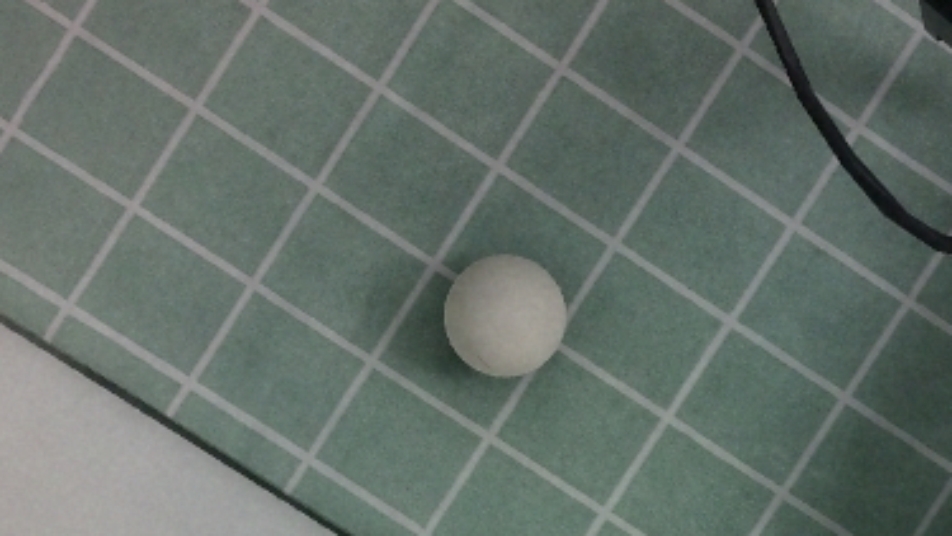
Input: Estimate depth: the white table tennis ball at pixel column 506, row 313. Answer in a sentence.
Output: That's 19.9 inches.
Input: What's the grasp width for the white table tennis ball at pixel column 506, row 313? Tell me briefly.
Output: Looks like 1.6 inches.
